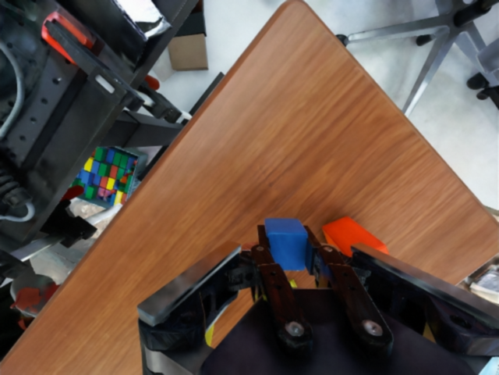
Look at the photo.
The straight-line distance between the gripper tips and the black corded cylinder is 29.0 cm.
